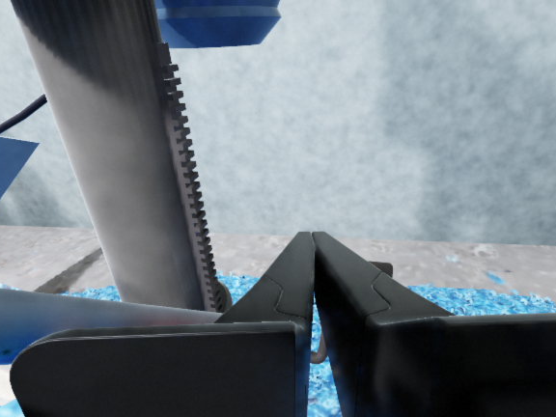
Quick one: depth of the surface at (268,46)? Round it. roughly 111 centimeters
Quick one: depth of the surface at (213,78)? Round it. roughly 119 centimeters
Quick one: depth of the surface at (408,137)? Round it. roughly 116 centimeters
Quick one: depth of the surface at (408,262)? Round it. roughly 123 centimeters
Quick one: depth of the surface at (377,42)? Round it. roughly 105 centimeters
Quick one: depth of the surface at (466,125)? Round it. roughly 111 centimeters
